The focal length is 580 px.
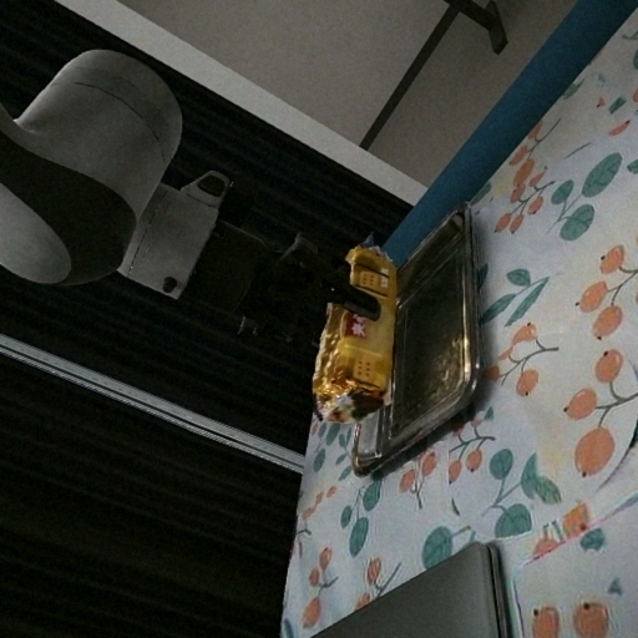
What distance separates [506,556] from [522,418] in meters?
0.09

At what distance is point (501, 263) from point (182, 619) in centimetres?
56.1

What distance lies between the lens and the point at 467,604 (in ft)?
1.11

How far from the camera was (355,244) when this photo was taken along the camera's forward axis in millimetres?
1036

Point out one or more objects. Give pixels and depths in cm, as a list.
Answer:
- yellow biscuit package [365,358]: 49.8 cm

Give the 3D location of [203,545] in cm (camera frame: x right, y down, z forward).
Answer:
(-16.1, 31.7, 80.5)

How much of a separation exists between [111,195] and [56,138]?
0.142 ft

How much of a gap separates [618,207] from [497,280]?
122 mm

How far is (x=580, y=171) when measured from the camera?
17.68 inches

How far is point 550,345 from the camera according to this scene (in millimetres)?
392

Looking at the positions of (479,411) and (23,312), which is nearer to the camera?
(479,411)

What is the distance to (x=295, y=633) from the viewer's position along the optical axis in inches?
21.84

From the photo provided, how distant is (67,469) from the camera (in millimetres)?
797

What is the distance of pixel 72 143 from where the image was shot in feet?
1.13

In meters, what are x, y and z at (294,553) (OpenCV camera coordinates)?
(-0.027, 0.262, 0.640)

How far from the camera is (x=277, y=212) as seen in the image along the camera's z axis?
1001 mm

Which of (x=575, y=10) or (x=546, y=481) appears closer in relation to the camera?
(x=546, y=481)

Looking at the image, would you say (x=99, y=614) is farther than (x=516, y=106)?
Yes
